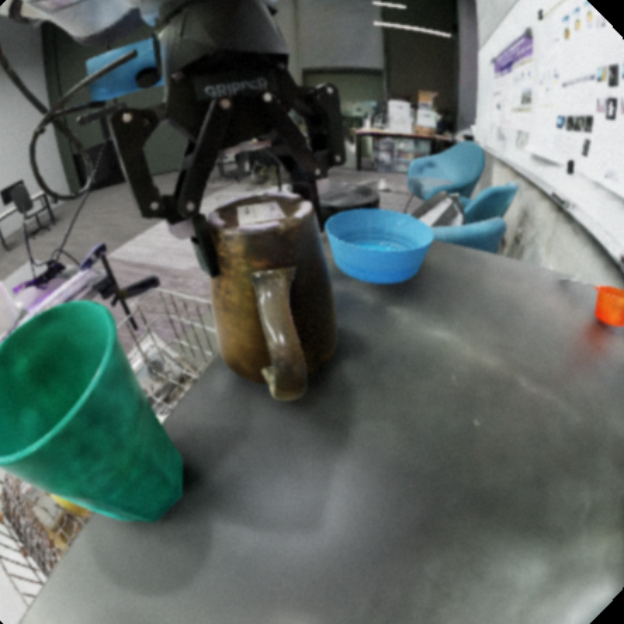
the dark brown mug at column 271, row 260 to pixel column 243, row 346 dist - 0.062 m
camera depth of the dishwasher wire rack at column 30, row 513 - 0.177 m
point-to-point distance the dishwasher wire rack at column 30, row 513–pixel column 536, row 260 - 1.822 m
